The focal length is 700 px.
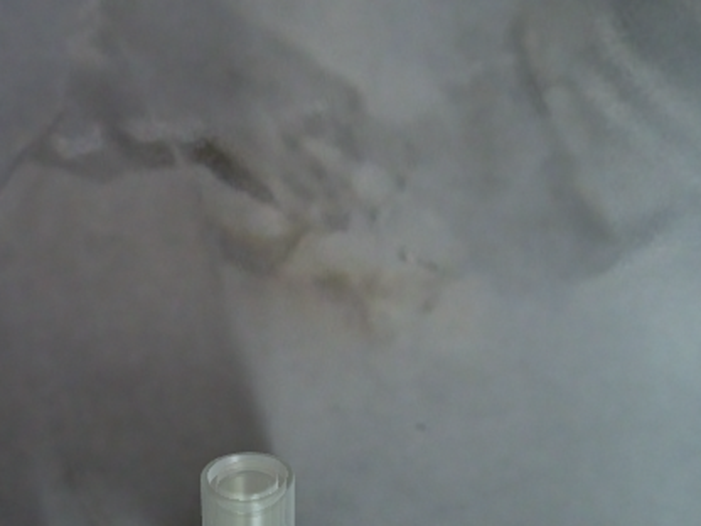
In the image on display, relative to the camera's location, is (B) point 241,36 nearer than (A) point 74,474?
Yes

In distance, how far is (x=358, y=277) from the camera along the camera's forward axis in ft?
0.382

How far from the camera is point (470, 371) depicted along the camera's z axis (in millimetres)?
121

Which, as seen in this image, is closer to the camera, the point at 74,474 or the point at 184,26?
the point at 184,26

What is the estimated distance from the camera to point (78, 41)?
0.347ft

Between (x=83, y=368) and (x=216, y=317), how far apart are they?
0.086ft

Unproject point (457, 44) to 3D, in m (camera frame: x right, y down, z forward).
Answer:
(0.016, -0.033, 0.107)

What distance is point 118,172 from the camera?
4.39 inches

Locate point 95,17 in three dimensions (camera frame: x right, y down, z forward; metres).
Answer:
(-0.039, -0.038, 0.105)

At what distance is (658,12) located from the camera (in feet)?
0.348

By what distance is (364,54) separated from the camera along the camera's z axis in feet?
0.351

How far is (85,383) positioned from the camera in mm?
121

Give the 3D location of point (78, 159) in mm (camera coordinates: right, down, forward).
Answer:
(-44, -17, 111)

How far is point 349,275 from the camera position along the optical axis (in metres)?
0.116

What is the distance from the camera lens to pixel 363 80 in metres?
0.108

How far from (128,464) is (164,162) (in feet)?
0.185

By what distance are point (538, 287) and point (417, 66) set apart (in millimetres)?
41

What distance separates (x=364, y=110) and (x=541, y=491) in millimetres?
74

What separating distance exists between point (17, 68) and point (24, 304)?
0.040m

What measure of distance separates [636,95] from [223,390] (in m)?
0.082
